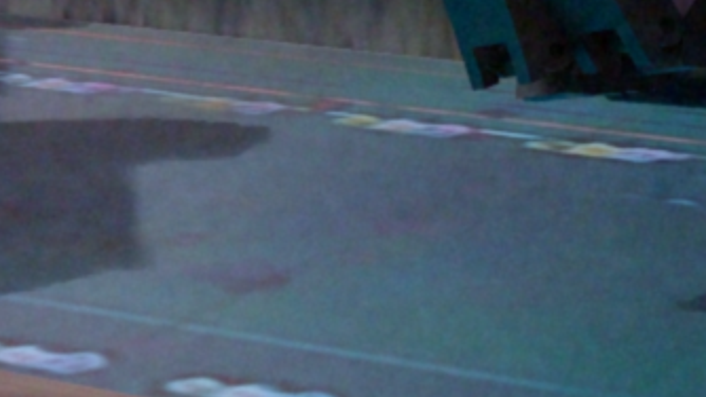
Which lies at a shorter distance from the camera: pixel (512, 7) or pixel (250, 146)? Tell me briefly.
That would be pixel (512, 7).
What is the depth value of pixel (20, 110)? Tell me briefly.
Estimated at 48.6 inches.
depth of pixel (533, 395)
Tell me briefly.
Around 36.0 inches.
What's the camera depth reading for pixel (502, 258)? Tell me briefly.
I'd say 40.7 inches.
I'd like the distance from the camera to pixel (502, 140). Tell me briefly.
Somewhere near 45.8 inches.
I want to know how far pixel (235, 256) is from the camera. Tell me briefly.
It's about 41.3 inches away.
Now find how far pixel (512, 7) is from pixel (533, 395). Tell me briefly.
It's about 4.5 inches.
